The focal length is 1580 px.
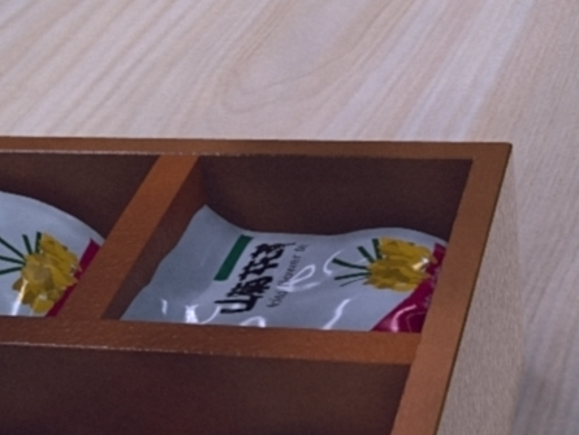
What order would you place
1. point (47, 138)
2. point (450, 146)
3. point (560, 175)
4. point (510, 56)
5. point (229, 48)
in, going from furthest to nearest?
1. point (229, 48)
2. point (510, 56)
3. point (560, 175)
4. point (47, 138)
5. point (450, 146)

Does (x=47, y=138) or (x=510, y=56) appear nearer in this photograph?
(x=47, y=138)

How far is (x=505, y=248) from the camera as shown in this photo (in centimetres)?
28.6

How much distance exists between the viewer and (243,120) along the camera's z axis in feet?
1.414

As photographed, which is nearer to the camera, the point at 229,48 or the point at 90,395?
the point at 90,395

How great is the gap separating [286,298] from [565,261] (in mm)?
96

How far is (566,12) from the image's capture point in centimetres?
46.6

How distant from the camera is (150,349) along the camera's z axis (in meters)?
0.249

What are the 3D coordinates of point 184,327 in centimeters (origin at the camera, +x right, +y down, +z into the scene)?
(-1.7, 1.8, 25.4)

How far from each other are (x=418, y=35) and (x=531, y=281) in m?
0.139

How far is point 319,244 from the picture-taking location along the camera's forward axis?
0.963 feet

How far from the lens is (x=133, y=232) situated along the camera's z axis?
0.282 metres

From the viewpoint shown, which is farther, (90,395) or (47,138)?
(47,138)

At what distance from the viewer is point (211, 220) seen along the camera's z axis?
30.6 cm

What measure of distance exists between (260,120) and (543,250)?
105 mm

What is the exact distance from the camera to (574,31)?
17.87 inches

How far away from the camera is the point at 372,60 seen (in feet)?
1.490

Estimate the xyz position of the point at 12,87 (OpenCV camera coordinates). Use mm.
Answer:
(-82, -38, 469)

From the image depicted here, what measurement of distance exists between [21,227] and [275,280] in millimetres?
54

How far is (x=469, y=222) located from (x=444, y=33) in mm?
202

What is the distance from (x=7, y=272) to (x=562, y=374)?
11.1 cm

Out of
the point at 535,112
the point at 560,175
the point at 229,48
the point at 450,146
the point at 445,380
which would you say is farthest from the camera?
the point at 229,48

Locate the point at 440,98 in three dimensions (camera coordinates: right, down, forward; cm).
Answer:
(4.1, -3.2, 42.8)
